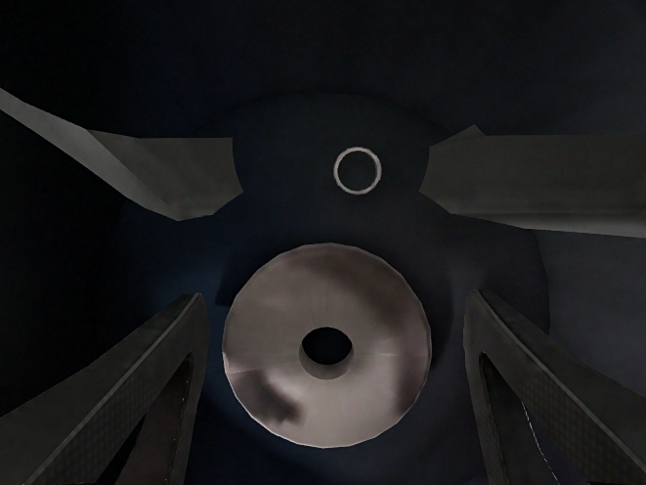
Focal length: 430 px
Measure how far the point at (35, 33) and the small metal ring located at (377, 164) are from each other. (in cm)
7.4
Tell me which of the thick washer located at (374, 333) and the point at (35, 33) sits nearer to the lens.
point at (35, 33)
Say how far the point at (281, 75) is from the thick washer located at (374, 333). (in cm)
6.7
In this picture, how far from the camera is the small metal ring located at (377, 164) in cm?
10.6
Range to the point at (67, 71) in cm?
8.7
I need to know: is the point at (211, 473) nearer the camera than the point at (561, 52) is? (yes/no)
no
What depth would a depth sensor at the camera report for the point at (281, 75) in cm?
10.4
